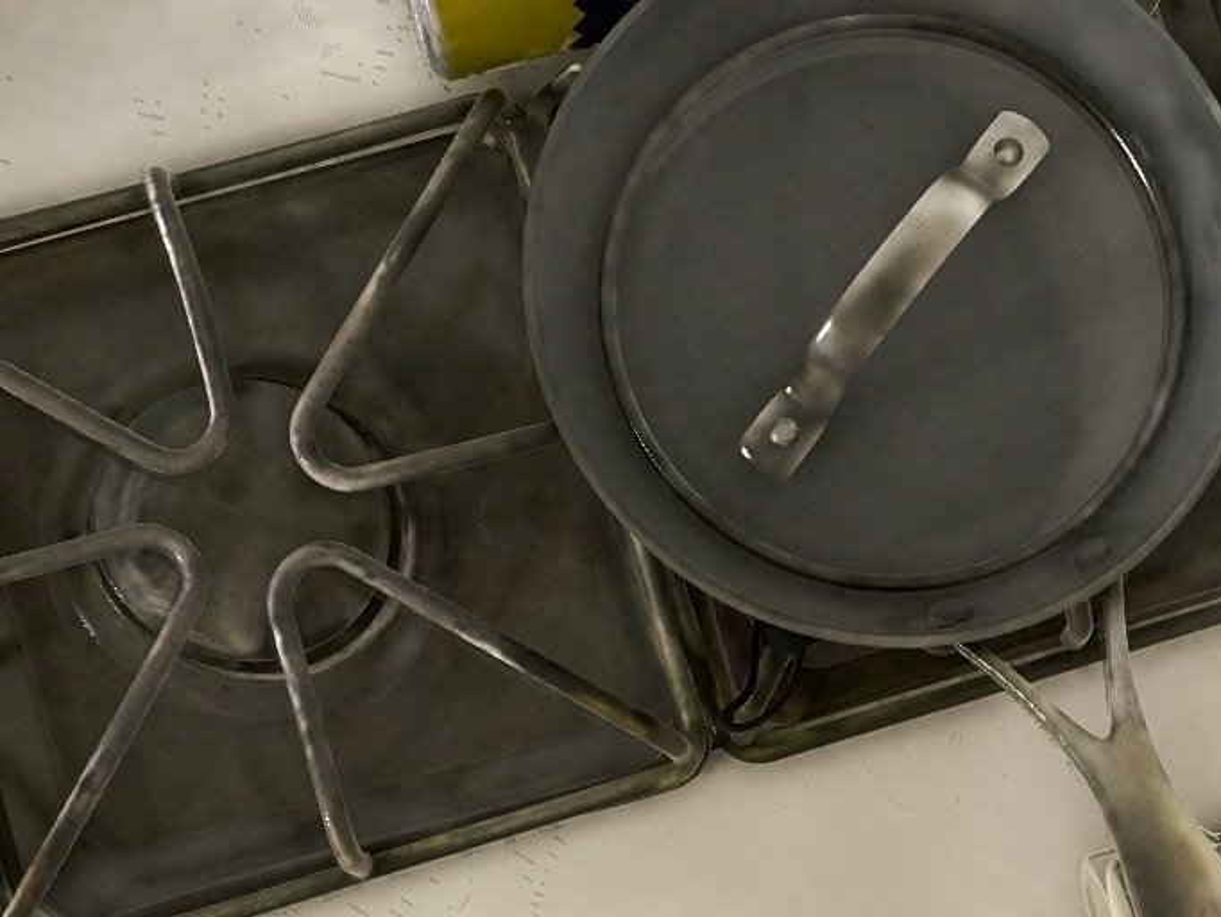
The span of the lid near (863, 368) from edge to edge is 6.6 inches.
